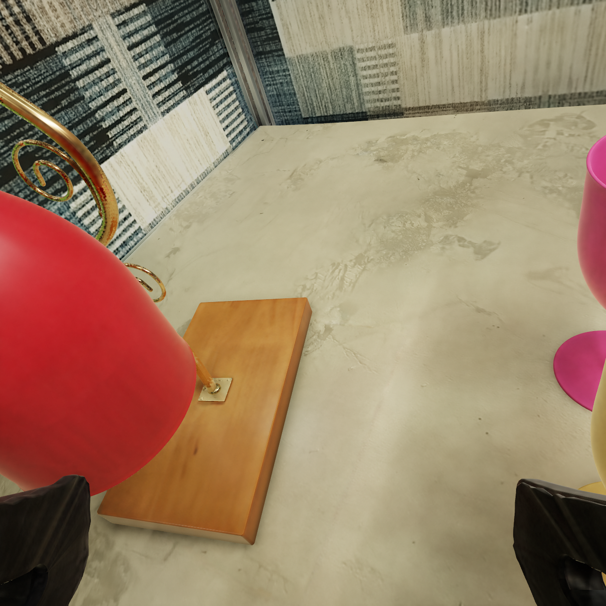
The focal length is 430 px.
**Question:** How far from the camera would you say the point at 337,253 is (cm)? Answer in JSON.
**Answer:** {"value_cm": 48.0}

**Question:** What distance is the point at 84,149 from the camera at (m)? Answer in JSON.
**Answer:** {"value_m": 0.204}

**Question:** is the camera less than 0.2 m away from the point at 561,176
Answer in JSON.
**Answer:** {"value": false}

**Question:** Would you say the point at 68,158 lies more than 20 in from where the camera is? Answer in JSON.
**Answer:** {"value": false}

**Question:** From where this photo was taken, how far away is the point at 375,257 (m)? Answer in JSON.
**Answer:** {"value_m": 0.458}

